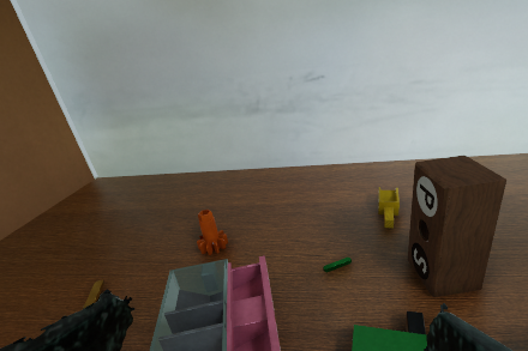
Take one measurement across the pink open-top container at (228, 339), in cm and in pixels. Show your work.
True size: about 9.6 cm
Edge pixels: (150, 347), (278, 335)
Size in pixels = sqrt((278 - 150)^2 + (347 - 335)^2) = 129 px
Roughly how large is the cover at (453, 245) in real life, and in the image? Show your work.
True size: about 13.8 cm
Edge pixels: (450, 294), (461, 155)
Size in pixels = sqrt((461 - 450)^2 + (294 - 155)^2) = 139 px
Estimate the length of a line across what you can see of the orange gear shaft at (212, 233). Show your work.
True size: about 5.2 cm
Edge pixels: (211, 253), (213, 215)
Size in pixels = sqrt((213 - 211)^2 + (253 - 215)^2) = 38 px
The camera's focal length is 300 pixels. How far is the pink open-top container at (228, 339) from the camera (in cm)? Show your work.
Distance from the camera = focal length * true size / size in pixels = 300 * 9.6 / 129 = 22.3 cm
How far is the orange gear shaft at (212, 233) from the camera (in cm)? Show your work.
Distance from the camera = focal length * true size / size in pixels = 300 * 5.2 / 38 = 41.1 cm
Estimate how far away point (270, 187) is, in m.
0.56
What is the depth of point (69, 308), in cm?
34.7
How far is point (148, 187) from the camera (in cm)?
62.3
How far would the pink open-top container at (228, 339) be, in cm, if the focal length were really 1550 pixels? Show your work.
Distance from the camera = focal length * true size / size in pixels = 1550 * 9.6 / 129 = 115.3 cm
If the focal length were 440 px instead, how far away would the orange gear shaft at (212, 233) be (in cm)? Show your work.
Distance from the camera = focal length * true size / size in pixels = 440 * 5.2 / 38 = 60.2 cm
